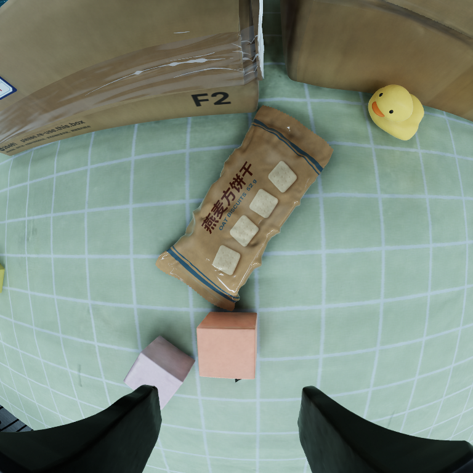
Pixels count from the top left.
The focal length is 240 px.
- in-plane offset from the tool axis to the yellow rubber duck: Right 10.9 cm, up 16.1 cm
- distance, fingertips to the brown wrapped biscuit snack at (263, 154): 14.2 cm
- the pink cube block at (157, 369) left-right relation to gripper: Left
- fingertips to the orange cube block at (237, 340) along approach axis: 5.0 cm
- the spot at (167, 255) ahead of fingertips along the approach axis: 8.2 cm
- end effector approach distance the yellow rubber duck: 3.5 cm
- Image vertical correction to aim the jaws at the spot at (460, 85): Up
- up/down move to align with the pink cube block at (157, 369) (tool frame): Down 1.6 cm
